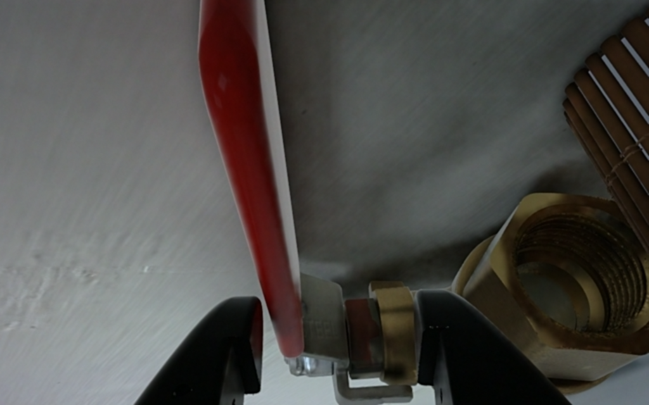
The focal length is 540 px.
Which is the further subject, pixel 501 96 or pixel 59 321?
pixel 59 321

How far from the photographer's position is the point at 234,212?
0.074m

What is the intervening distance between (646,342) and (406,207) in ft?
0.123

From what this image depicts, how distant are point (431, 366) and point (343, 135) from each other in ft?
0.099

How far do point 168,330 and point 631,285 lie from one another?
3.18 inches

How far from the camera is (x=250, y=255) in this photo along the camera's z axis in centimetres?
8.5

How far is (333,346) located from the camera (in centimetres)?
8.8

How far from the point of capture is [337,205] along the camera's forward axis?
0.079 m

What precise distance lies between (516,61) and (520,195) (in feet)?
0.117

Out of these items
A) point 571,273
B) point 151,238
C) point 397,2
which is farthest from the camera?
point 571,273

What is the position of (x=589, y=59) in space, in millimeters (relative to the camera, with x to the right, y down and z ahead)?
(31, -17, 63)

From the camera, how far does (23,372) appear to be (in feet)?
0.340

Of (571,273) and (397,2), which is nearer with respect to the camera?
(397,2)

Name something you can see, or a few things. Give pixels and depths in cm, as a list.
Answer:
- brass ball valve (253, 126): 3.5 cm

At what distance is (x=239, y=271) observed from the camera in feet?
0.294

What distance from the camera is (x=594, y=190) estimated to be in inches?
3.83

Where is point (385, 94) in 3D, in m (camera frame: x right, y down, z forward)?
(0.007, -0.012, 0.060)

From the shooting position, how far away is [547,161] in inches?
3.29
